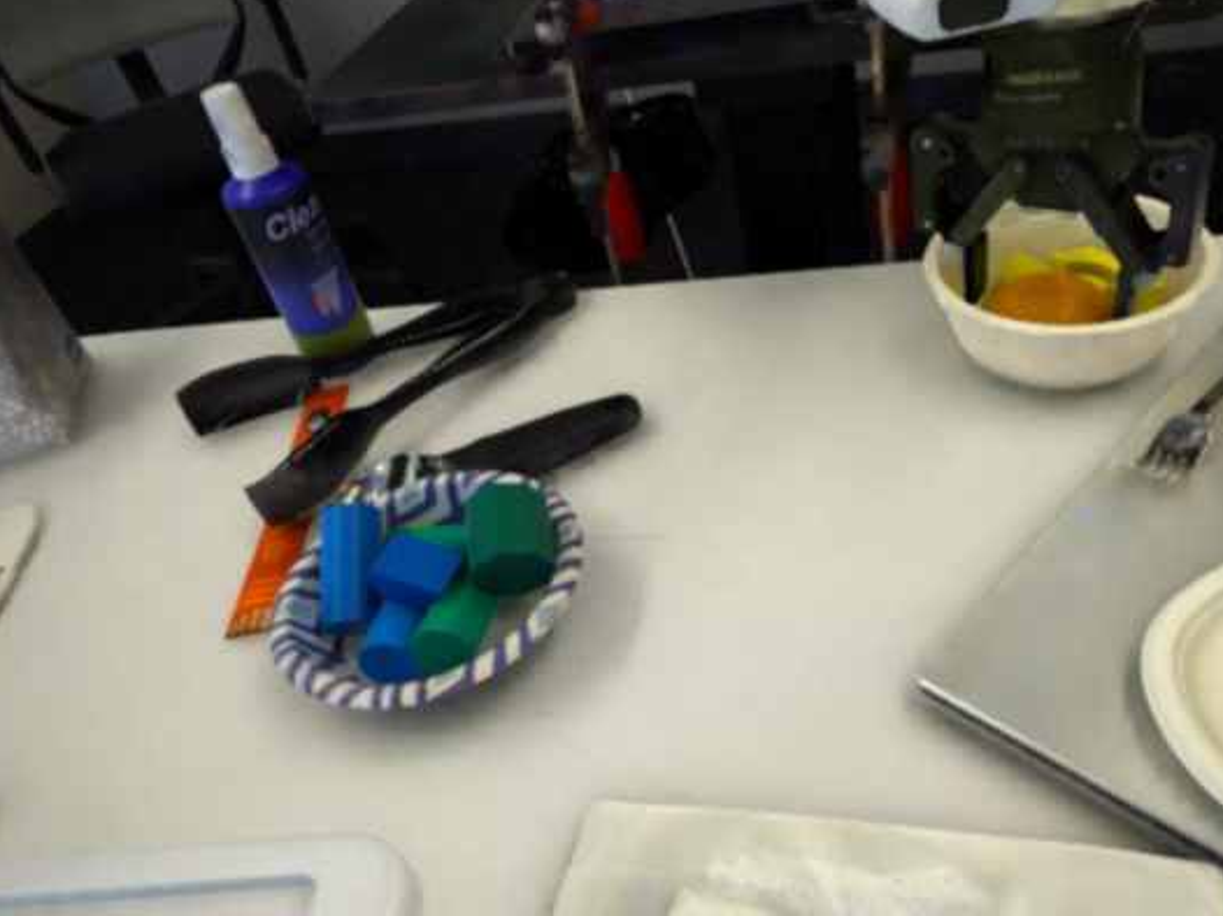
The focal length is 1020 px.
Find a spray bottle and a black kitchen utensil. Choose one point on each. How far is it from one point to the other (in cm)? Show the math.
Spray bottle: pixel (326, 287), depth: about 66.1 cm
Black kitchen utensil: pixel (503, 324), depth: about 66.7 cm
Difference across the image: about 11.6 cm
Depth difference = 66.7 - 66.1 = 0.6 cm
Distance = sqrt(difference across the image^2 + depth difference^2) = sqrt(11.6^2 + 0.6^2) = 11.6 cm
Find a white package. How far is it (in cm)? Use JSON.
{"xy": [638, 875], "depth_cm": 36.2}
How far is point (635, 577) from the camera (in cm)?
51.1
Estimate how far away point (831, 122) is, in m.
1.56
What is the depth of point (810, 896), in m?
0.34
